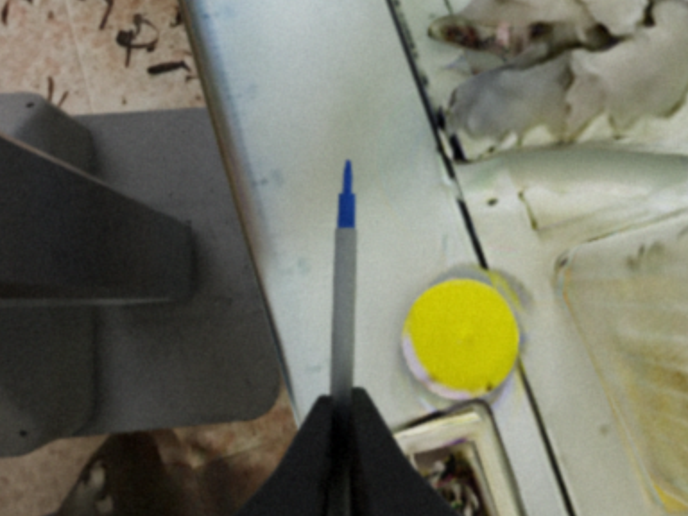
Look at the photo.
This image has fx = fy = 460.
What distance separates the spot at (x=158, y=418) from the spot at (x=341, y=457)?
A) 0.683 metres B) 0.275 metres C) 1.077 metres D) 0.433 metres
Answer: A) 0.683 metres
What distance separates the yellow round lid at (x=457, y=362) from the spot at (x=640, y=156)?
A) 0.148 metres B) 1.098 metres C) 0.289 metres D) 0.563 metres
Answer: A) 0.148 metres
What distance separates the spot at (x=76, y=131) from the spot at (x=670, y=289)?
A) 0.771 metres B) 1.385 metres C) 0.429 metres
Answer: A) 0.771 metres
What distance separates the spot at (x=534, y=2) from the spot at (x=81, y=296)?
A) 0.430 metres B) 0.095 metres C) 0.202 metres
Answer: A) 0.430 metres
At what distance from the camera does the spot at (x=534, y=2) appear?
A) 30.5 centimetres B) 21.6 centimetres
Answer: B) 21.6 centimetres
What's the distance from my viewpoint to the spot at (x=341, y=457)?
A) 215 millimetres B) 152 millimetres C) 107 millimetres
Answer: C) 107 millimetres
